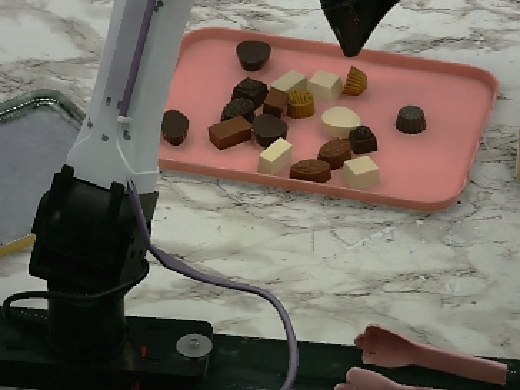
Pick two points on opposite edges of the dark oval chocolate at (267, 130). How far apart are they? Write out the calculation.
Actual size ≈ 3.2 cm
Edges: (252, 130), (288, 130)
Apparent size = 288 - 252 = 36 px
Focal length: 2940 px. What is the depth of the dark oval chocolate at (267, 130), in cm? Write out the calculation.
Distance = focal length × actual size / apparent size = 2940 × 3.2 / 36 = 261.3 cm
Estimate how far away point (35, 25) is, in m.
2.826
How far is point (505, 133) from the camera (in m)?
2.686
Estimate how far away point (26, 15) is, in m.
2.840
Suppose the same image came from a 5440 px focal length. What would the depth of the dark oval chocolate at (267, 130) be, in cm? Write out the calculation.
Distance = focal length × actual size / apparent size = 5440 × 3.2 / 36 = 483.6 cm
